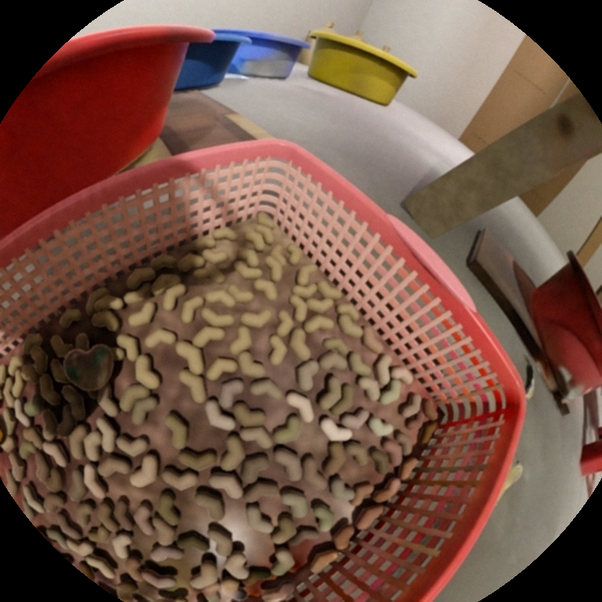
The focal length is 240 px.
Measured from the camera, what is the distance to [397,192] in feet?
1.09

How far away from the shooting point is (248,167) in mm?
145

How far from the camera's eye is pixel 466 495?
71 mm

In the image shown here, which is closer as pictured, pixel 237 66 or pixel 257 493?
pixel 257 493

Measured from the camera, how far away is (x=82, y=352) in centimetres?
8.0

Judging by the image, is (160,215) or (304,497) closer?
(304,497)

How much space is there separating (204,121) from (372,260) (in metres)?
0.37

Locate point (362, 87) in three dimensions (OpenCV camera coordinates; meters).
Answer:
(0.311, -1.079, 0.849)

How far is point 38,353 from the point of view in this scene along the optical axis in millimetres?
77

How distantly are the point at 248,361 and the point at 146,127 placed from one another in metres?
0.27

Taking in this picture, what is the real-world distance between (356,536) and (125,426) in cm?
14.0

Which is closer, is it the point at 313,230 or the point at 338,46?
the point at 313,230

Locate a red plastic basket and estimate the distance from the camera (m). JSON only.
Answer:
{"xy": [181, 168], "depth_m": 0.112}

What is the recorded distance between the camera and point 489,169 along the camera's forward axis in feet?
0.61

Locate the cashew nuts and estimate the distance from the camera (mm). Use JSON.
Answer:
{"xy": [223, 423], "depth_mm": 100}

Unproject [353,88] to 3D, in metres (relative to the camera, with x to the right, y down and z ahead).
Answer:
(0.267, -1.076, 0.860)

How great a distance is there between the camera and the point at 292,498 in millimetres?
89

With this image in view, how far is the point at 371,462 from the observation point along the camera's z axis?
4.52 inches

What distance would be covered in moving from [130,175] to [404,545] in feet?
0.77
